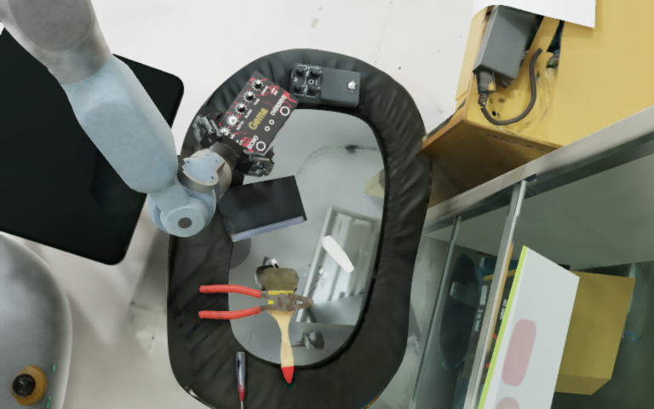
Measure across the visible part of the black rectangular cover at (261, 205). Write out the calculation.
Real size ≈ 14.2 cm
Endpoints: (221, 217), (299, 195)
Size in pixels = √((299 - 221)² + (217 - 195)²) = 81 px
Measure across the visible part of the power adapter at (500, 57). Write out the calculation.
Real size ≈ 6.6 cm
Endpoints: (478, 50), (521, 64)
Size in pixels = √((521 - 478)² + (64 - 50)²) = 45 px
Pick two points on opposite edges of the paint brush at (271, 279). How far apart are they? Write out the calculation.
Real size ≈ 7.6 cm
Endpoints: (254, 277), (297, 284)
Size in pixels = √((297 - 254)² + (284 - 277)²) = 44 px
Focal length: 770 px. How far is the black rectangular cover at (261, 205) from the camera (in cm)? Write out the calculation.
Distance from the camera = focal length × real size / size in pixels = 770 × 14.2 / 81 = 135.0 cm
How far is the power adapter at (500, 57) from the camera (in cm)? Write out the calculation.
Distance from the camera = focal length × real size / size in pixels = 770 × 6.6 / 45 = 112.9 cm
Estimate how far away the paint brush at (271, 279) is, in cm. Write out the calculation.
Distance from the camera = focal length × real size / size in pixels = 770 × 7.6 / 44 = 133.0 cm
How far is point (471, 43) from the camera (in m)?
1.226
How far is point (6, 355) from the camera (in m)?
1.431
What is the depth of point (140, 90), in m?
0.960
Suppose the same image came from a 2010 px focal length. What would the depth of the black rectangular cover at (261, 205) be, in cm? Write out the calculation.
Distance from the camera = focal length × real size / size in pixels = 2010 × 14.2 / 81 = 352.4 cm
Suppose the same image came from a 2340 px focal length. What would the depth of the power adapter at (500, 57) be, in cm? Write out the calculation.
Distance from the camera = focal length × real size / size in pixels = 2340 × 6.6 / 45 = 343.2 cm
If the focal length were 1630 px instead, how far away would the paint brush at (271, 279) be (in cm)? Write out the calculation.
Distance from the camera = focal length × real size / size in pixels = 1630 × 7.6 / 44 = 281.5 cm
